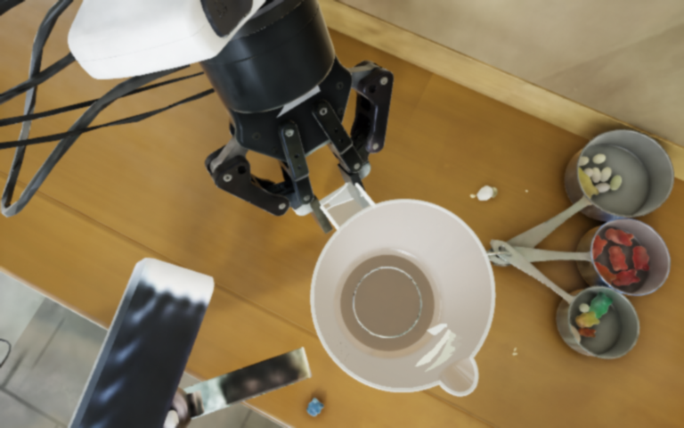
[INFO] depth reading for the plastic measuring jug: 41.6 cm
[INFO] the measuring cups distance from viewpoint: 44.2 cm
[INFO] the green jelly sweet near [598, 306] z distance from camera: 41.1 cm
[INFO] distance camera to the red jelly sweet near [622, 240]: 42.7 cm
[INFO] estimated width of the plastic measuring jug: 13.2 cm
